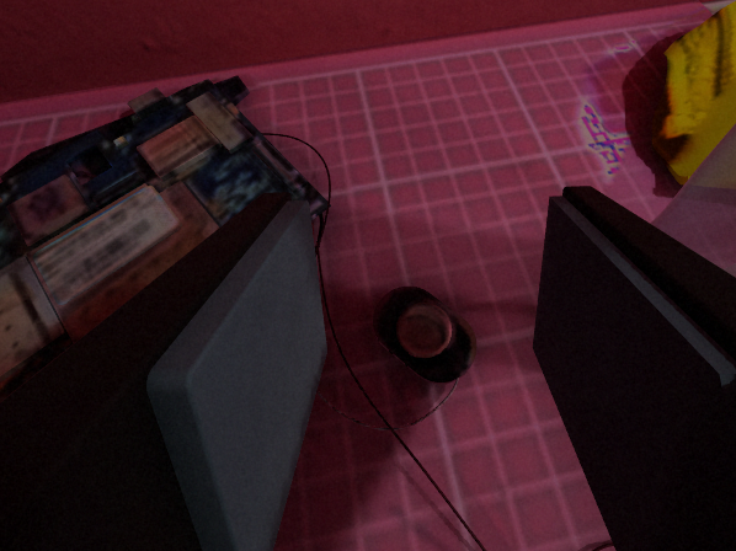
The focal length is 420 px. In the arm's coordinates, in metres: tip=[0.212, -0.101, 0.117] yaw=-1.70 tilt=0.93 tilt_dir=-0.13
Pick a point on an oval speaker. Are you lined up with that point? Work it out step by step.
Oval speaker: at (453, 351)
Spot straight below the gripper: (425, 330)
Gap right in the image ≈ 0.006 m
Gap up in the image ≈ -0.004 m
Image right, in the arm's axes = (cos(yaw), sin(yaw)) = (cos(-1.70), sin(-1.70)) = (-0.129, -0.992)
Image up, in the arm's axes = (-sin(yaw), cos(yaw)) = (0.992, -0.129)
Move = gap right × image right + gap up × image up = 0.006 × (-0.129, -0.992) + (-0.004) × (0.992, -0.129) = (-0.005, -0.005) m
Target = tip + move = (0.212, -0.101) + (-0.005, -0.005) = (0.207, -0.106) m
Distance to move = √((-0.005)² + (-0.005)²) = 0.007 m
Lined up (within 0.02 m)? 0.007 < 0.02, so yes
